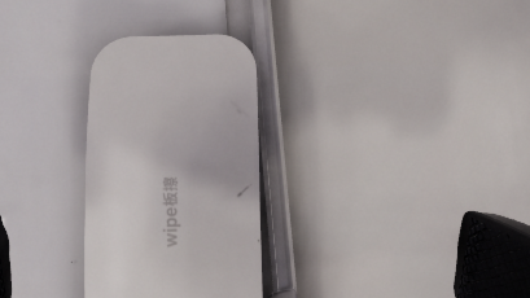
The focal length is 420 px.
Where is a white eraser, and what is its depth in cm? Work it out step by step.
Location: (185, 193)
Edge pixels: (85, 206), (260, 206)
Apparent span = 260 − 85 = 175 px
Real span ≈ 5.9 cm
Distance from the camera = focal length × real span / apparent span = 420 × 5.9 / 175 = 14.2 cm
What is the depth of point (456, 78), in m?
0.189
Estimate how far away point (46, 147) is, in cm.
17.4
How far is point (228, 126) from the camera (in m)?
0.144
